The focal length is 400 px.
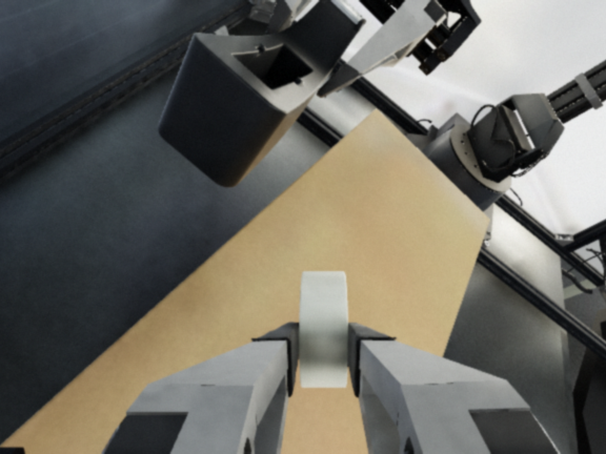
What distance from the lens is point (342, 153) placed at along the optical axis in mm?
386

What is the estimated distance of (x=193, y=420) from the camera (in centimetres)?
8.0

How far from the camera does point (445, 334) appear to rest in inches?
13.14

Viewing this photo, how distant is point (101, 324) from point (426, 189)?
0.331 meters

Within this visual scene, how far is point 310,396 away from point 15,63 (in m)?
0.348

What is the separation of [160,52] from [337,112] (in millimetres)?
272

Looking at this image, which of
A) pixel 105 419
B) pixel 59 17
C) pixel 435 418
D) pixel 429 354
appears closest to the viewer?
pixel 435 418

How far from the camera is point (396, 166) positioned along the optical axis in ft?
1.375

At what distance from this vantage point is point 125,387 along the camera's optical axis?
20.8 cm

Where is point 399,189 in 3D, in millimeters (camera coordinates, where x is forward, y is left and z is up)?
(402, -97, 37)

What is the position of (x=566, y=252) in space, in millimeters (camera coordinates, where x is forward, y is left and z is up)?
(759, -509, -50)

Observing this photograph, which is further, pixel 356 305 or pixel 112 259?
pixel 112 259

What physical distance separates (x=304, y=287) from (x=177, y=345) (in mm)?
104

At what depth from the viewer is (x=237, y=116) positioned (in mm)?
197

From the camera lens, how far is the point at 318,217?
33.0 cm

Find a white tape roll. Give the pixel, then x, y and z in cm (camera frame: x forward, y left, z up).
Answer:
(321,338), at (15.6, -0.7, -4.3)

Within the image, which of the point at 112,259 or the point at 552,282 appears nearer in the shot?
the point at 112,259

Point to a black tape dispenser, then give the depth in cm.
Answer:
(260,104), 18.8 cm

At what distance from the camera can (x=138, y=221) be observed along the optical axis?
39.4 cm
